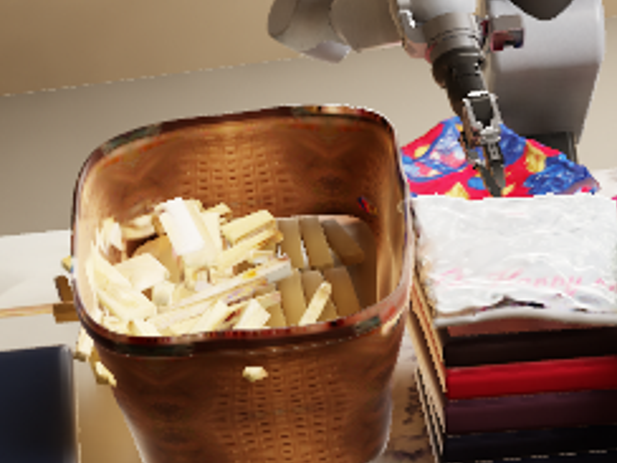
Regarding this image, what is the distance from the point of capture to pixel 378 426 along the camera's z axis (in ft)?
9.28

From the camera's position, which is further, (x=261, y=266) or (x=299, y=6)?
(x=299, y=6)

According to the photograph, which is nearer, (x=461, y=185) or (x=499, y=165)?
(x=499, y=165)

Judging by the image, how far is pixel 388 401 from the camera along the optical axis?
283.5 centimetres

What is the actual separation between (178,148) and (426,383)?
1.643 ft

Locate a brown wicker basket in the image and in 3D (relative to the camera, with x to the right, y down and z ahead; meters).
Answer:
(345,401), at (0.042, 0.192, 2.767)

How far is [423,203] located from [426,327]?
0.15m

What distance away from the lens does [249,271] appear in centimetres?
299.4

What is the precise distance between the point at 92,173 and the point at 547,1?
825 mm

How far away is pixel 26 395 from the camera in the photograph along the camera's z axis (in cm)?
296.8

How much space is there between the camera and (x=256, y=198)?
319.1 cm

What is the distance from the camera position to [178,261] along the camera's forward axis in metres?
3.09

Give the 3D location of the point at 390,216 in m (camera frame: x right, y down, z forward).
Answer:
(0.101, -0.019, 3.000)

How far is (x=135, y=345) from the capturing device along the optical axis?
2700 millimetres

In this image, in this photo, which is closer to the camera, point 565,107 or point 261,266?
point 261,266

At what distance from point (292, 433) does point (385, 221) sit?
1.410ft

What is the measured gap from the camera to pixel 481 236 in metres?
2.83

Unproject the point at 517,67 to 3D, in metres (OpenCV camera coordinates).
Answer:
(0.306, -0.241, 3.601)
